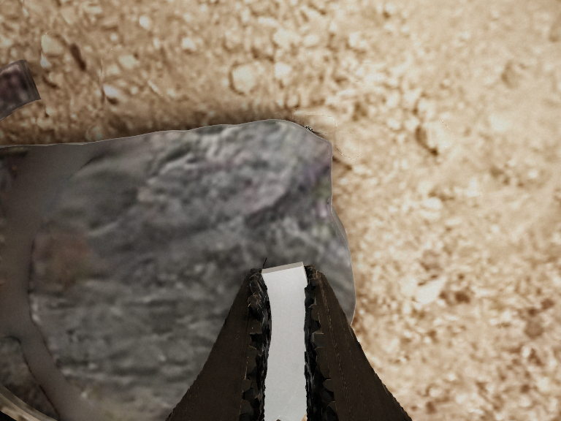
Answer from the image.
Which of the spot at (337,371) or the spot at (185,164) is the shorter distance from the camera?
=> The spot at (337,371)
Judge whether the spot at (516,213) lies more than 60 millimeters away from the camera.
=> Yes
what depth is the spot at (537,180) at
In mm, please.
=> About 134 millimeters
Tell me the distance from the viewpoint to the spot at (427,65). In mm, please.
=> About 131 millimeters
Report the point-to-point distance between the spot at (427,65) and the spot at (516,213). In mm, please.
=> About 51 millimeters
I'd like the distance from the camera to the spot at (366,86). In mm, please.
=> About 131 millimeters
Range to the spot at (437,256), in mm?
=> About 139 millimeters
Give the 3D distance separating the spot at (537,180) and the spot at (437,256). In mm, please.
=> About 37 millimeters
